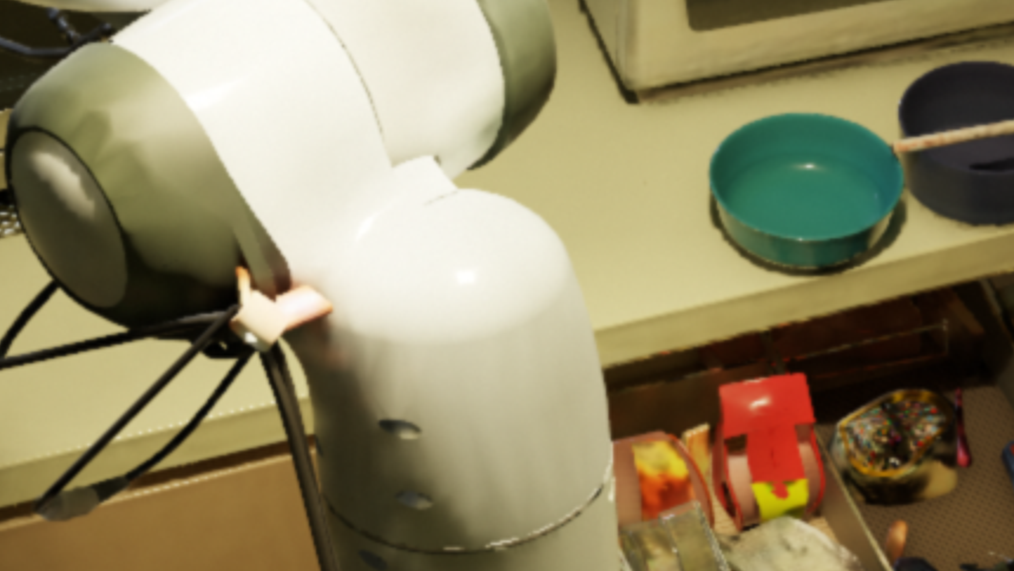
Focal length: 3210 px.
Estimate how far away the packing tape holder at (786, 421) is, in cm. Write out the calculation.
Physical size ≈ 8.8 cm
Opposite edges: (752, 379), (774, 518)
Size in pixels = √((774 − 752)² + (518 − 379)²) = 141 px
Distance from the camera = focal length × physical size / size in pixels = 3210 × 8.8 / 141 = 200.3 cm
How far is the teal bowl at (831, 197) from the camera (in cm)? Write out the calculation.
Physical size ≈ 11.5 cm
Opposite edges: (712, 191), (903, 191)
Size in pixels = 903 − 712 = 191 px
Distance from the camera = focal length × physical size / size in pixels = 3210 × 11.5 / 191 = 193.3 cm
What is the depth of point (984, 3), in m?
2.047
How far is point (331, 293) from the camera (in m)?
1.134
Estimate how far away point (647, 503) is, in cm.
198.5
